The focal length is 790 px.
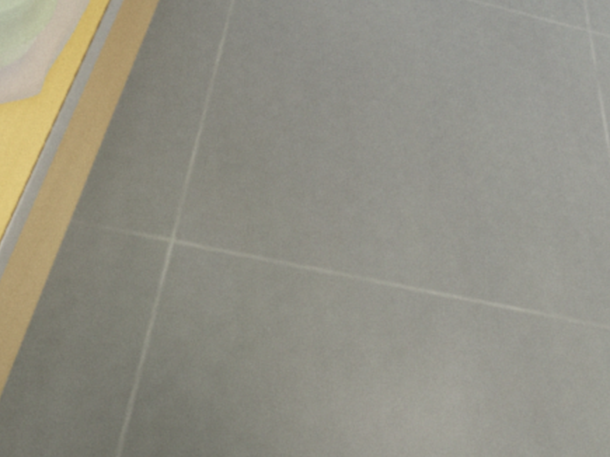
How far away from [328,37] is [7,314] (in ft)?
2.253

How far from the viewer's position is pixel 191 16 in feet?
3.778

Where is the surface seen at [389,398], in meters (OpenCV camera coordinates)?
(0.093, 0.187, 0.862)

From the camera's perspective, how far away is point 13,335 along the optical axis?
674 millimetres

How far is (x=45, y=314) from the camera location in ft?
2.763

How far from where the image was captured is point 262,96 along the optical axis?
1.089m

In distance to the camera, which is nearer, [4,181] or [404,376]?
[4,181]

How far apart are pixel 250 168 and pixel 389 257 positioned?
8.21 inches

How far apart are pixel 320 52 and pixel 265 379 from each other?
52.8 centimetres

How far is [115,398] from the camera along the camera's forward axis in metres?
0.804

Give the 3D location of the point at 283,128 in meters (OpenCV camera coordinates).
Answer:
(-0.027, -0.134, 1.063)

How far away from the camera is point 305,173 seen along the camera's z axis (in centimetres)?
102.5

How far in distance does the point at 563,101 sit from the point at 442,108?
0.699 feet

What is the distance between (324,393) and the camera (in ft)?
2.792

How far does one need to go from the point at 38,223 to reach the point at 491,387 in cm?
51.8

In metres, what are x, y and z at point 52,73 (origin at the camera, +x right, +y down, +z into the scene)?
(-0.244, -0.150, 0.790)

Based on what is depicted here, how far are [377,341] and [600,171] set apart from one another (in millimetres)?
475

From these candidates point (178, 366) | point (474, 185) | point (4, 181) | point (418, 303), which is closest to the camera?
point (4, 181)

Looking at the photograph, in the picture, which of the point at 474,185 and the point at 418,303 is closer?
the point at 418,303

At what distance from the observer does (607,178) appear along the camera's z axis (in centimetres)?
113.5

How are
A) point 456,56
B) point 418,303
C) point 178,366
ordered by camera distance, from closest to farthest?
point 178,366 → point 418,303 → point 456,56

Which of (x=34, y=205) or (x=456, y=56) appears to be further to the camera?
(x=456, y=56)

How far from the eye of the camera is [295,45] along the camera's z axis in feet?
3.810
